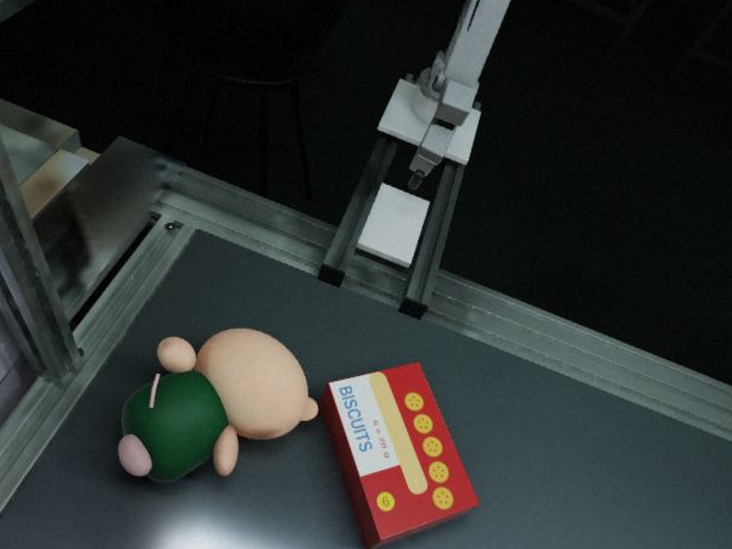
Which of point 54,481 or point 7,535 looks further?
point 54,481

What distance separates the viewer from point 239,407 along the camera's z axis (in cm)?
46.9

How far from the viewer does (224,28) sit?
1219mm

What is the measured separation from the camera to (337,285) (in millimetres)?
666

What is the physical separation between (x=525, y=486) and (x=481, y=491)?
0.053m

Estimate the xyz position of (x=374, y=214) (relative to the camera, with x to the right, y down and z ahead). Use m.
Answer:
(0.011, -0.078, 0.719)

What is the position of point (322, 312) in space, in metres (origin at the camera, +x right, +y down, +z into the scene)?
(-0.052, 0.044, 0.642)

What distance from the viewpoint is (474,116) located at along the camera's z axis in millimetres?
858

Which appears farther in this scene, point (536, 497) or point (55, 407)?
point (536, 497)

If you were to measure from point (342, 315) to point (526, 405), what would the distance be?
0.789ft

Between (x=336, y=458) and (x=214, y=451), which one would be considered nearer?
(x=214, y=451)

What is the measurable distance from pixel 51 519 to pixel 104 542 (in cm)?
4.8

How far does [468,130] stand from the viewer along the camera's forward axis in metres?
0.832

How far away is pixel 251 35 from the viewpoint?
1231 mm

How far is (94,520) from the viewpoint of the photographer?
46.2cm

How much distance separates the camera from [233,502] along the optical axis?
498 mm

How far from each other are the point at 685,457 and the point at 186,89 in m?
1.167
